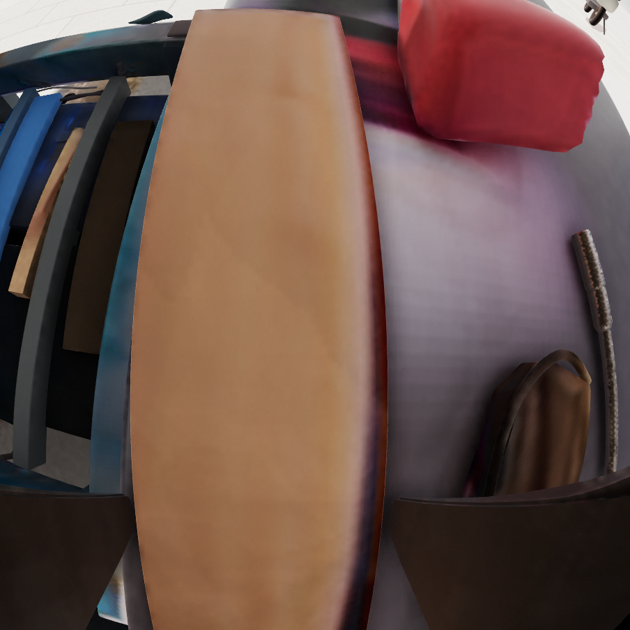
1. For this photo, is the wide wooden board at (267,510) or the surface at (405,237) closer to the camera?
the wide wooden board at (267,510)
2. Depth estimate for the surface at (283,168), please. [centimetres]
8.1 cm
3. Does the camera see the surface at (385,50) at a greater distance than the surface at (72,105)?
nope
